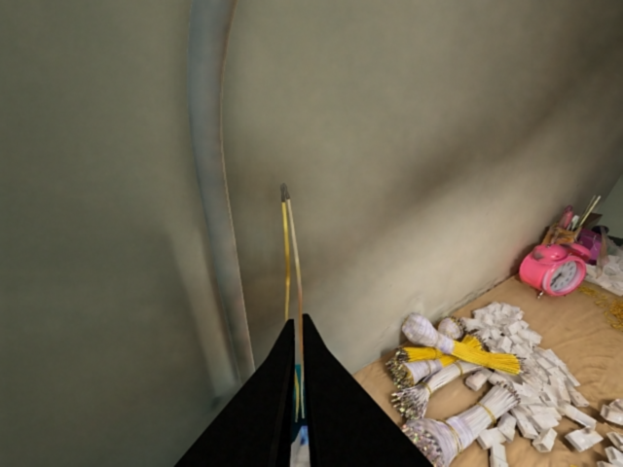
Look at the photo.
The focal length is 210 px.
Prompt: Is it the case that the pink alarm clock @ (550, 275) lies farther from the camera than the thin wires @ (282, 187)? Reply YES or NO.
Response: YES

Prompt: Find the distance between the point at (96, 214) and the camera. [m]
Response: 0.098

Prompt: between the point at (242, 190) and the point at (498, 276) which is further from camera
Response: point at (498, 276)

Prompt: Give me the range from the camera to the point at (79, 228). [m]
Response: 0.097

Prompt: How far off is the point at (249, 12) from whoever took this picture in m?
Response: 0.097

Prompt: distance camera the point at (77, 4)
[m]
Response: 0.074

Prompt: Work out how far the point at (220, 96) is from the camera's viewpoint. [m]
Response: 0.078

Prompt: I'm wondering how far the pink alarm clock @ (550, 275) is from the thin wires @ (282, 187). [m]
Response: 0.584

